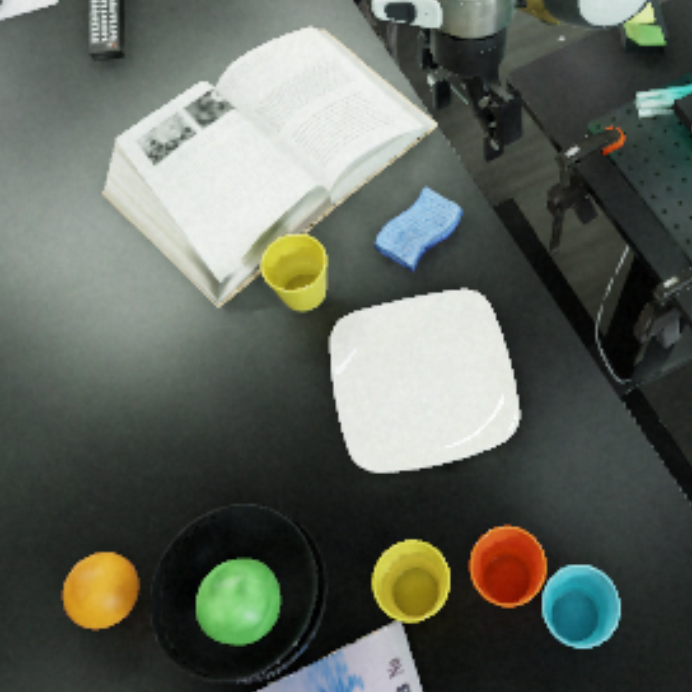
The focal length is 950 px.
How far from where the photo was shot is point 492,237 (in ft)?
4.015

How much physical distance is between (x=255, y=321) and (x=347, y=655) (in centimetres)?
40.5

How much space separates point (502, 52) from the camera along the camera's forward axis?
0.871 m

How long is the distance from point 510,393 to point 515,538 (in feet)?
0.592

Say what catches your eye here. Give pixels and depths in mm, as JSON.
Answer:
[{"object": "blue sponge", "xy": [400, 232], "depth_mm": 1221}, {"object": "black bowl", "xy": [225, 660], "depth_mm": 1034}, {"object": "yellow cup", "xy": [400, 596], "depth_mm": 1070}, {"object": "white plate", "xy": [393, 362], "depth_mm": 1173}, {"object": "open book", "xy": [253, 181], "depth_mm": 1214}, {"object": "green ball", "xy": [237, 606], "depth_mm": 975}]

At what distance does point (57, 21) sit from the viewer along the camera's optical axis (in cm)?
145.2

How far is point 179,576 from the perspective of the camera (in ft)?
3.482

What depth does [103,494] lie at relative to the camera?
1163 mm

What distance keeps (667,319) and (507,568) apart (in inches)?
14.95

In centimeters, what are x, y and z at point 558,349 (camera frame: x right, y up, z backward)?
(26.3, -0.4, -115.4)

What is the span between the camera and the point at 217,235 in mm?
1207

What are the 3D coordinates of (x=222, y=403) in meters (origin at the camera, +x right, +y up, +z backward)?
(-0.141, -0.063, -1.186)

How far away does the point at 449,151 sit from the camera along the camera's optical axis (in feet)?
4.207

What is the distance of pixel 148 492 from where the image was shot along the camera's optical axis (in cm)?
115.7
